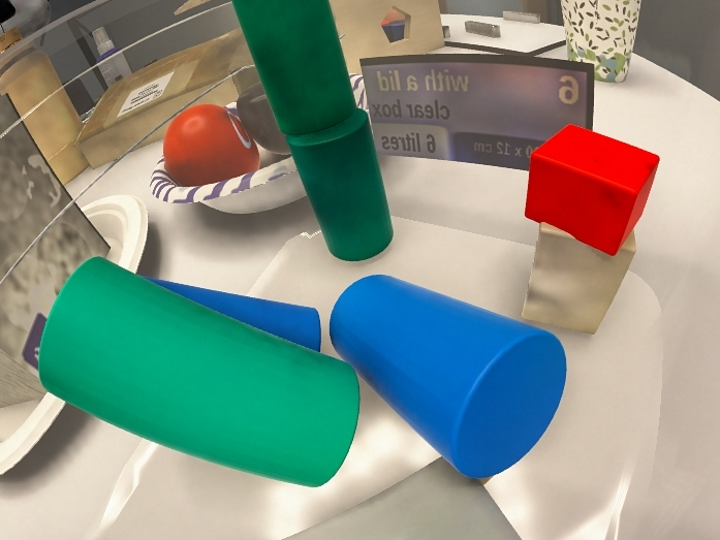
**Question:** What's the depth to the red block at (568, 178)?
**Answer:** 6.5 cm.

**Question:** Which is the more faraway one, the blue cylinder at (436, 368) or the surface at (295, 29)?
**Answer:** The surface at (295, 29).

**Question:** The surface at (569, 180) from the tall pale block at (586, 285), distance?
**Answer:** 3.3 cm.

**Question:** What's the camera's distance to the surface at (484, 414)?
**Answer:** 4.9 cm.

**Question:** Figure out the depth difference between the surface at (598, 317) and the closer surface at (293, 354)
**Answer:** 2.5 cm.

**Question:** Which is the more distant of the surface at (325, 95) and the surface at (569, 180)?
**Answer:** The surface at (325, 95).

